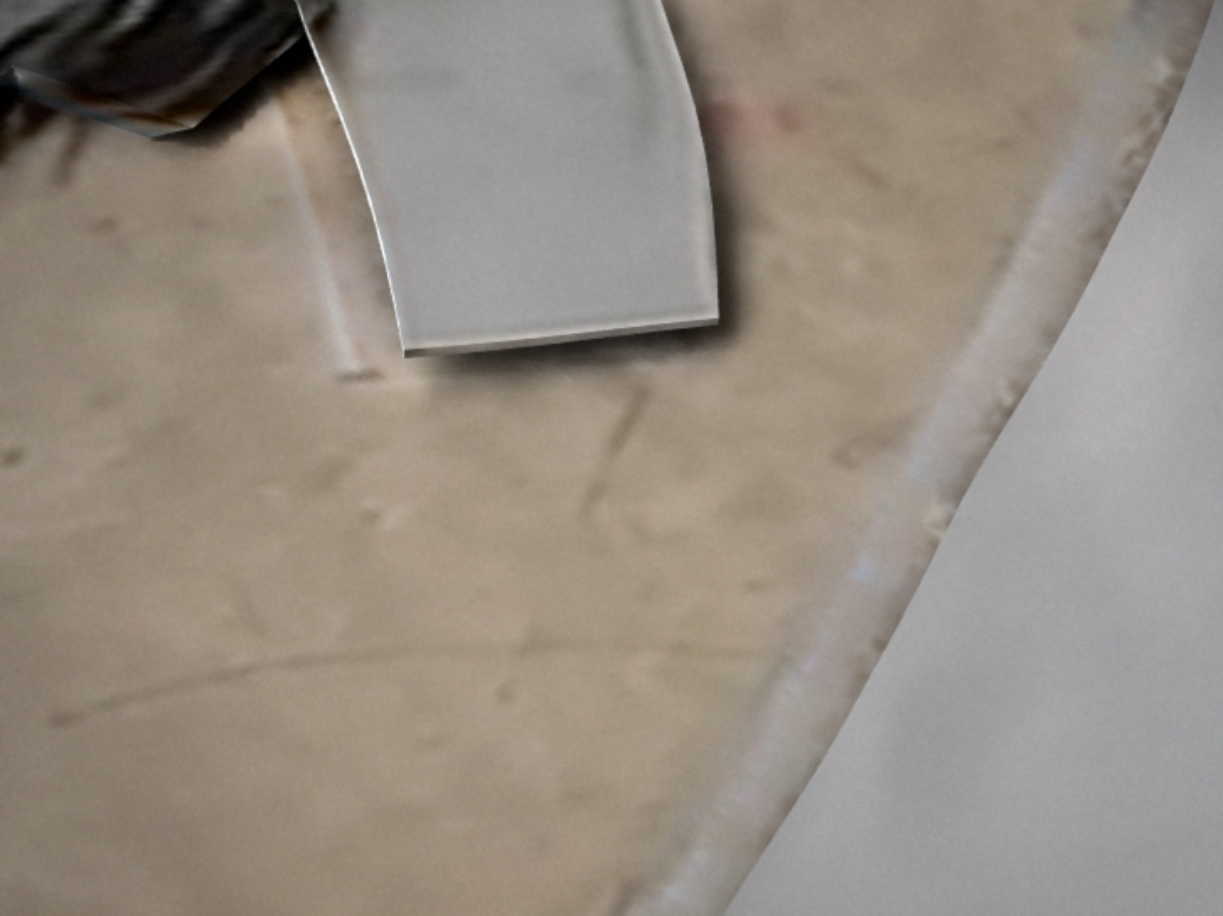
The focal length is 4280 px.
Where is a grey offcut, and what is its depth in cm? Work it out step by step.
Location: (563, 130)
Edges: (352, 152), (695, 112)
Size in the image = sqrt((695 - 352)**2 + (152 - 112)**2) = 345 px
Actual size ~ 10.1 cm
Distance from the camera = focal length * actual size / size in the image = 4280 * 10.1 / 345 = 125.3 cm
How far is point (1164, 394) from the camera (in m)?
1.186
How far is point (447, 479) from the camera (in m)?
1.201
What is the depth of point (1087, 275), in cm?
124.1
